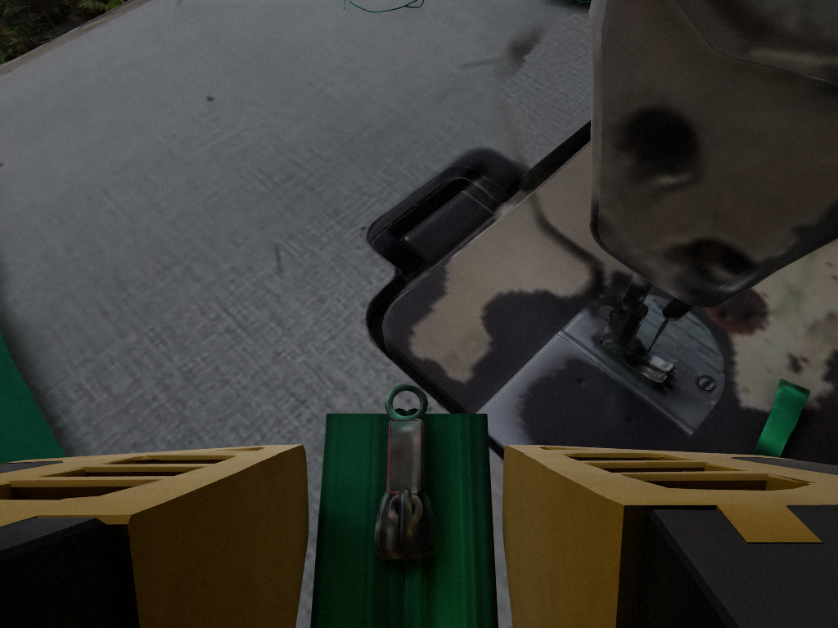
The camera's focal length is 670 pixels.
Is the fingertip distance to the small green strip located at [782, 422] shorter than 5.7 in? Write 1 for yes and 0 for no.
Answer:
0
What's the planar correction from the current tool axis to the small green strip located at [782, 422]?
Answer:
right 5.4 in, then down 2.2 in
